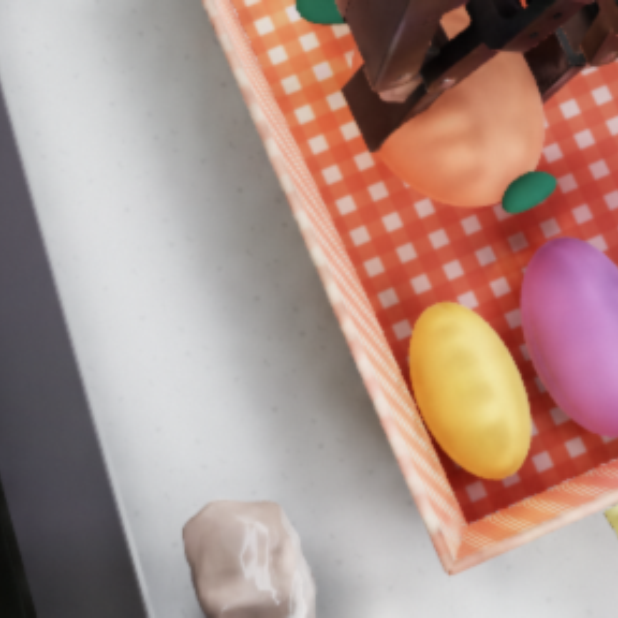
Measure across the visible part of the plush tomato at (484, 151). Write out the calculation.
Real span ≈ 4.1 cm
Opposite edges: (424, 195), (542, 111)
Span in pixels = √((542 − 424)² + (195 − 111)²) = 145 px
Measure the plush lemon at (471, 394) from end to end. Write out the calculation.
Real span ≈ 5.3 cm
Opposite edges: (427, 306), (511, 473)
Span in pixels = √((511 − 427)² + (473 − 306)²) = 187 px
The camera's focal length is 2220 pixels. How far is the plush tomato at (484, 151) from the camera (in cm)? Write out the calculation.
Depth = focal length × real span ÷ span in pixels = 2220 × 4.1 ÷ 145 = 62.8 cm
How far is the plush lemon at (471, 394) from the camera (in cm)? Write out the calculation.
Depth = focal length × real span ÷ span in pixels = 2220 × 5.3 ÷ 187 = 62.9 cm
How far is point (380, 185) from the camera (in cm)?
67.9
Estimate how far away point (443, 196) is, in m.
0.614
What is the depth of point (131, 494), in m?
0.660
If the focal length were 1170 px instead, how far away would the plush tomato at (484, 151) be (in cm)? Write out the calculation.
Depth = focal length × real span ÷ span in pixels = 1170 × 4.1 ÷ 145 = 33.1 cm
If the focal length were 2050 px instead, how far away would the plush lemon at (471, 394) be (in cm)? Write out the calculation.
Depth = focal length × real span ÷ span in pixels = 2050 × 5.3 ÷ 187 = 58.1 cm
